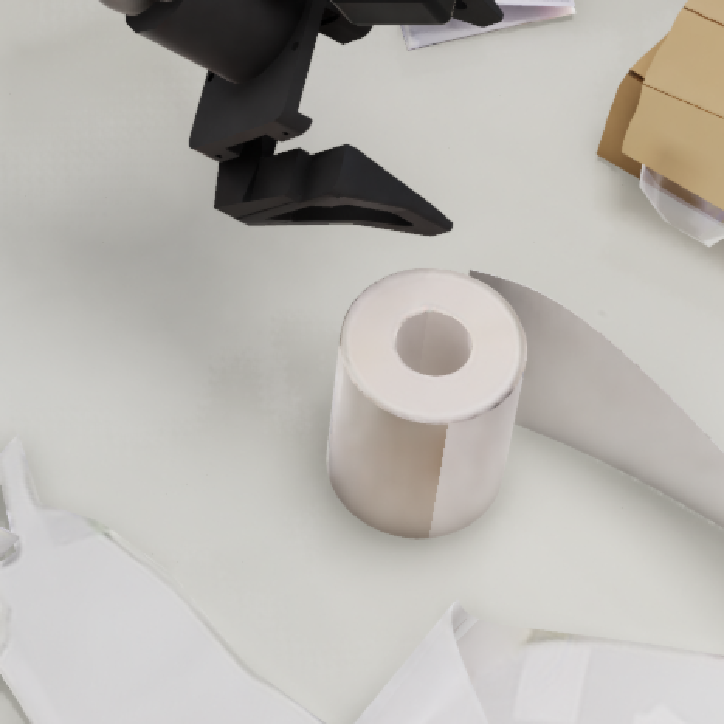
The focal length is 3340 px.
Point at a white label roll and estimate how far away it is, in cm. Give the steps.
Location: (451, 362)
Edge pixels: (395, 536), (448, 269)
Size in pixels = sqrt((448 - 395)^2 + (536 - 269)^2) = 272 px
Actual size ≈ 11.2 cm
Distance from the camera = focal length * actual size / size in pixels = 3340 * 11.2 / 272 = 137.5 cm
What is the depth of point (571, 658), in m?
1.323
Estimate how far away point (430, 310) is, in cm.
130.3
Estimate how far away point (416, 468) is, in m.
1.301
